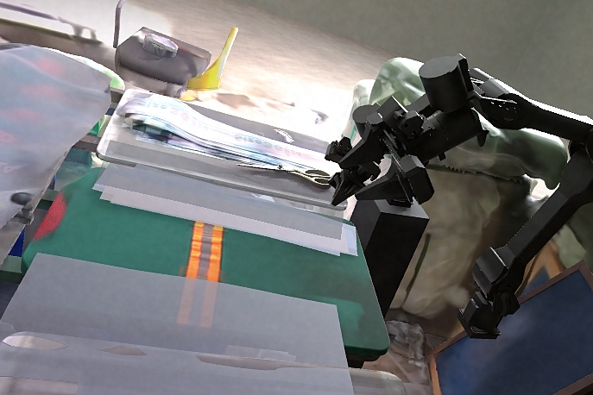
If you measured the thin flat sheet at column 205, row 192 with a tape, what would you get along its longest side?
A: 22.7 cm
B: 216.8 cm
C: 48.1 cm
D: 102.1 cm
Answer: C
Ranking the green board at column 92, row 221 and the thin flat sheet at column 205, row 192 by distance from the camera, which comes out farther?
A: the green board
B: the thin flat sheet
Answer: B
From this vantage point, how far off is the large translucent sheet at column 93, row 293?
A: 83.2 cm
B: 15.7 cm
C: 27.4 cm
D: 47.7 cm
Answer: A
